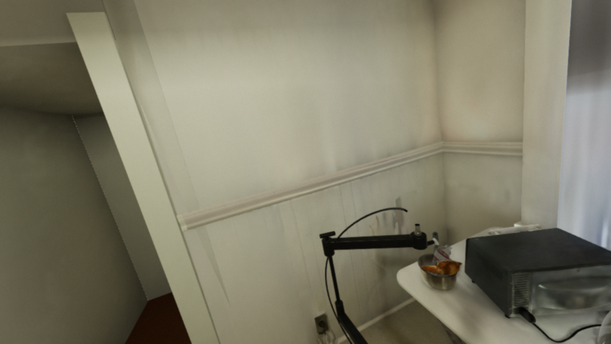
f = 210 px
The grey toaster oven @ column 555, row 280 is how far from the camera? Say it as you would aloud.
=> sixty-eight centimetres
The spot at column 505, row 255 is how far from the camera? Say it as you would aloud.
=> seventy-six centimetres
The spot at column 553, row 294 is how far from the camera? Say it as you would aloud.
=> sixty-seven centimetres
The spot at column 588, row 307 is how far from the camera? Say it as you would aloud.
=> sixty-six centimetres
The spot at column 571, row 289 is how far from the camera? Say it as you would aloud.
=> sixty-six centimetres
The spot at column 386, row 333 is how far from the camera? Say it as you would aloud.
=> one hundred fifty centimetres
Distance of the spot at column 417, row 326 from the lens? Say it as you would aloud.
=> one hundred fifty-one centimetres
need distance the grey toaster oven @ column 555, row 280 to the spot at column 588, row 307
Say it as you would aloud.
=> eleven centimetres
